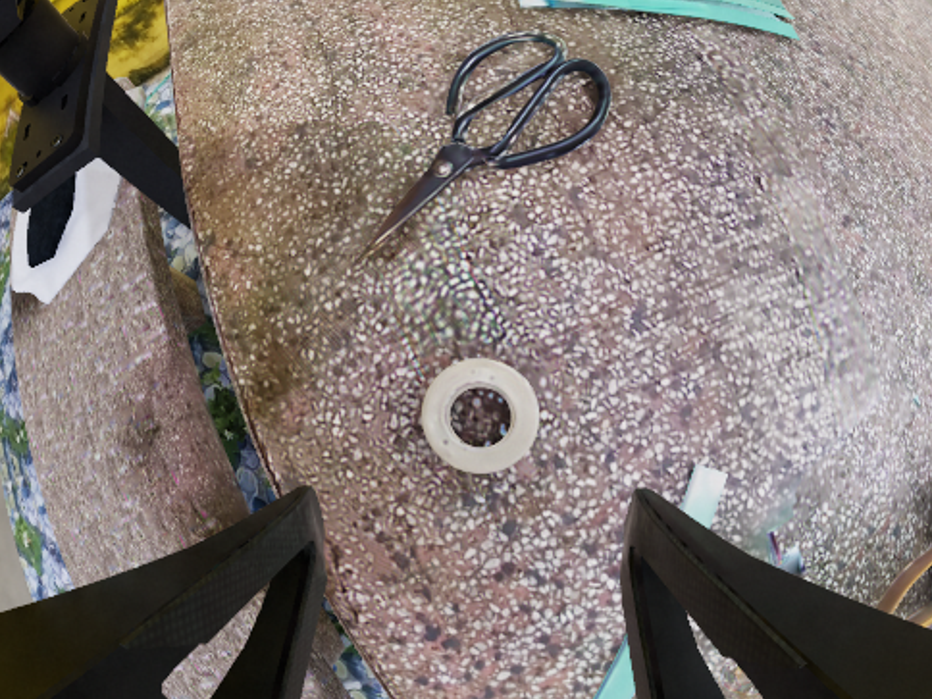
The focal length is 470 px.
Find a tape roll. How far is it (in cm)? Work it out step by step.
Position in the image: (507, 447)
Edges: (421, 415), (539, 415)
Span in the image = 539 − 421 = 118 px
Physical span ≈ 4.2 cm
Distance = focal length × physical span ÷ span in the image = 470 × 4.2 ÷ 118 = 16.7 cm
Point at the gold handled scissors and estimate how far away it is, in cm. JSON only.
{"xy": [902, 586], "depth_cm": 12.8}
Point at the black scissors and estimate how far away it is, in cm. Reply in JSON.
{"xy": [447, 162], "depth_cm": 20.8}
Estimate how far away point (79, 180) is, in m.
0.47
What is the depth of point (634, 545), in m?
0.08
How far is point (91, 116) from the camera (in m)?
0.22
